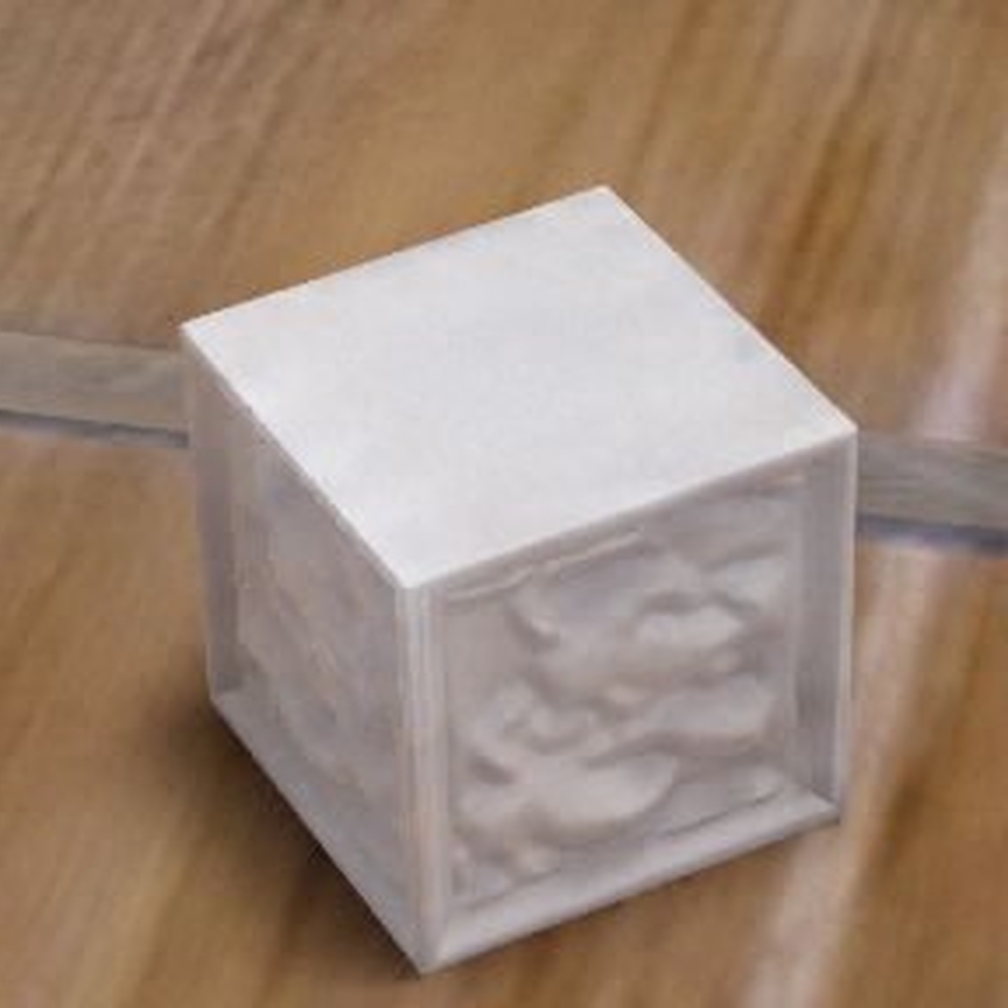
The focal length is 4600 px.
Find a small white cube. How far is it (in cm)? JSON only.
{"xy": [642, 645], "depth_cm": 47.3}
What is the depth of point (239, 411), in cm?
48.7
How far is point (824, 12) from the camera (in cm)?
63.0
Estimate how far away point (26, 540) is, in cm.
55.0
